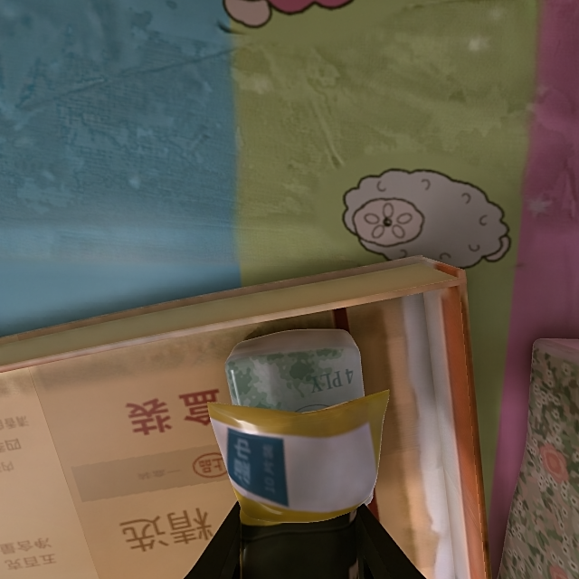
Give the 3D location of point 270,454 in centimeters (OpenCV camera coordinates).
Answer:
(-0.5, 4.9, 8.1)

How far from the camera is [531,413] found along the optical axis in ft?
0.460

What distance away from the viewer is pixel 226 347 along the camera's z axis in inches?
5.33

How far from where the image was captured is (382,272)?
0.126 m

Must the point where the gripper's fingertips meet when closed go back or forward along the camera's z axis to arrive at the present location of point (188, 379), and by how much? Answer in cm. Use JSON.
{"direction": "forward", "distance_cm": 3.8}

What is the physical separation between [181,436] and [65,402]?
6.0cm

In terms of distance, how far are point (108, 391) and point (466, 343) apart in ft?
0.537

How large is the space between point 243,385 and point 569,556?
0.500ft

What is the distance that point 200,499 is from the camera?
150 mm

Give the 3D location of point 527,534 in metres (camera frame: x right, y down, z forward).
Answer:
(0.120, 0.123, 0.139)

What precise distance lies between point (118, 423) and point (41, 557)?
0.098 m

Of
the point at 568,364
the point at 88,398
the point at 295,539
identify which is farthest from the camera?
the point at 88,398

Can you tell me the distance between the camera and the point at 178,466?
0.146 m

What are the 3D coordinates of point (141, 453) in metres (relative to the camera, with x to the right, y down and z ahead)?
(-0.078, 0.086, 0.145)

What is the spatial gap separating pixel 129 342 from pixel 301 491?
76mm

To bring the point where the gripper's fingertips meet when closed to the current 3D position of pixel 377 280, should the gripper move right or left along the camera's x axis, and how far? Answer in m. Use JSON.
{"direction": "right", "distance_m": 0.033}

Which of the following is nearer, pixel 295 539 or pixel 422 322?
pixel 295 539

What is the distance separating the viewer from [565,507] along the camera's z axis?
118mm

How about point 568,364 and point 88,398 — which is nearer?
point 568,364

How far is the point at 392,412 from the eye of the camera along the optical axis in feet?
0.466

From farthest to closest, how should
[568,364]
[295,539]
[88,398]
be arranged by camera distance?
[88,398] → [568,364] → [295,539]

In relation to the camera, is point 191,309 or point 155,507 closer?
point 191,309

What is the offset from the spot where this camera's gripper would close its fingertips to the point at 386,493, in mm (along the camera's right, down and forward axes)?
(49, 29, 50)

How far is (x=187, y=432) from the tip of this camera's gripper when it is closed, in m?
0.071

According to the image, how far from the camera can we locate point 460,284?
9.8 centimetres

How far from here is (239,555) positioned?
84mm

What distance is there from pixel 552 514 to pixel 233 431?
0.505ft
